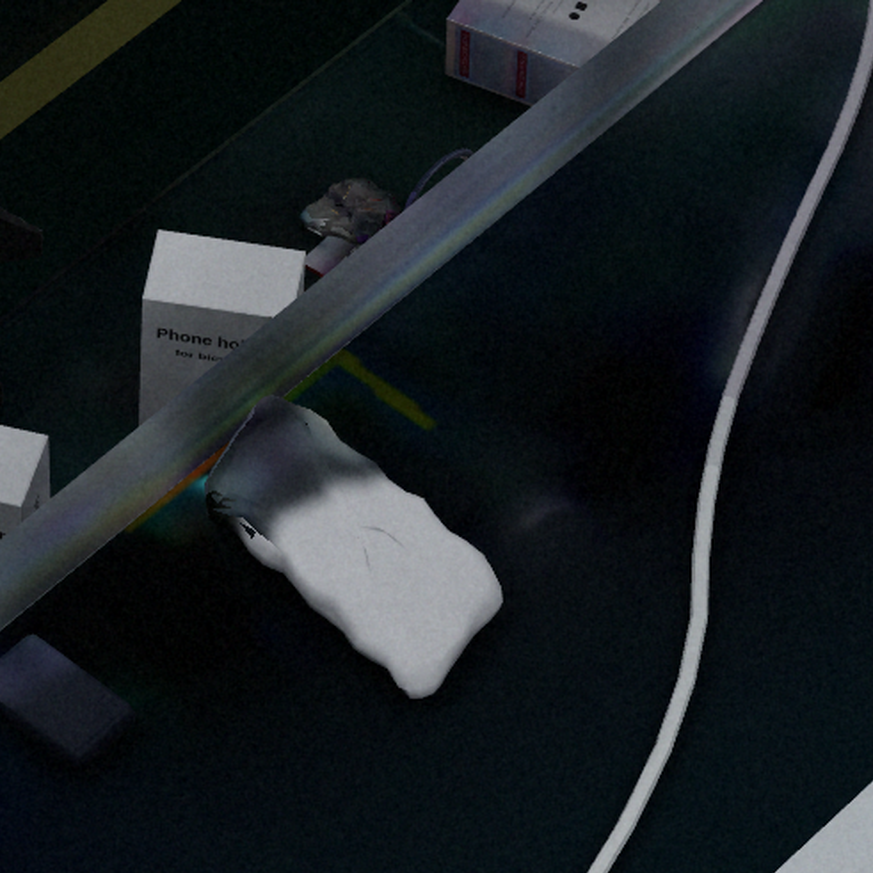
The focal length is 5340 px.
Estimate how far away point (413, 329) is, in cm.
207.1
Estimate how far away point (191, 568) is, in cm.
199.9
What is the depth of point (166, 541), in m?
2.007
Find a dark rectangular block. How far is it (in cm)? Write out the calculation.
Pixel: (13, 683)
Opposite edges: (27, 737), (79, 667)
Span in the image = sqrt((79 - 27)^2 + (737 - 667)^2) = 87 px
Actual span: about 3.4 cm
Depth = focal length * actual span / span in the image = 5340 * 3.4 / 87 = 208.7 cm
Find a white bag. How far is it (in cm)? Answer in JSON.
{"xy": [351, 559], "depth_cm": 198.0}
